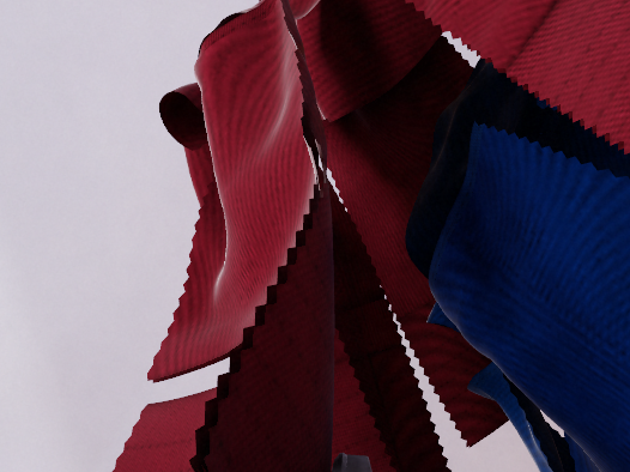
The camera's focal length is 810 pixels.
Operator: What's the camera's distance to the spot at [173, 25] (inches)? Round it.
Robot: 18
Operator: Estimate depth: the spot at [1, 391]. In inches, please. Round it.
Robot: 20
Operator: Please report the distance between the lens and the spot at [476, 282]. In inches, please. Round it.
Robot: 7
Operator: So how much further back is the spot at [440, 223] than the spot at [291, 348], then (inches)? Round it.
Robot: 5
Operator: Estimate the camera's range to the spot at [229, 466]. In inches, please. Round it.
Robot: 4
Operator: The spot at [426, 242] is how far from the camera (inches)? Round it.
Robot: 9
Operator: The spot at [229, 466] and the spot at [1, 391]: distance (inches)? Round it.
Robot: 18
